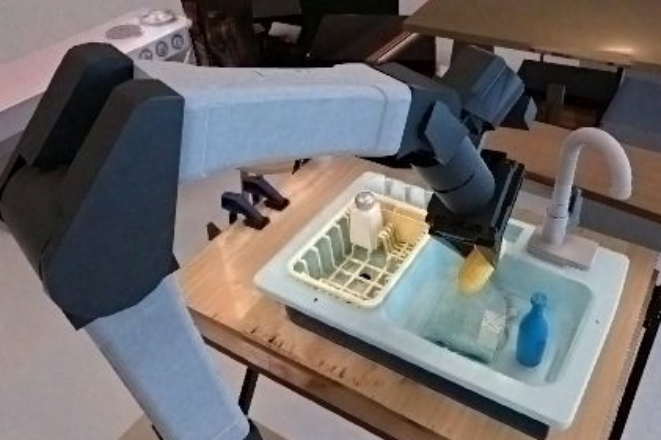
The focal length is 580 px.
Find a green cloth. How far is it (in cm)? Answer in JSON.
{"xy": [473, 321], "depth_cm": 70.6}
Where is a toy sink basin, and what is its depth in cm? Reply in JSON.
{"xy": [402, 319], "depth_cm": 71.4}
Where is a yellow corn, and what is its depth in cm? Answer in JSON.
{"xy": [476, 277], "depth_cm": 63.5}
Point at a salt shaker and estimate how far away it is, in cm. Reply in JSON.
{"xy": [365, 234], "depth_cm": 77.2}
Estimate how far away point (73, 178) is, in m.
0.284
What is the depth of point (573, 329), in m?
0.707
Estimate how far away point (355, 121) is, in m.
0.405
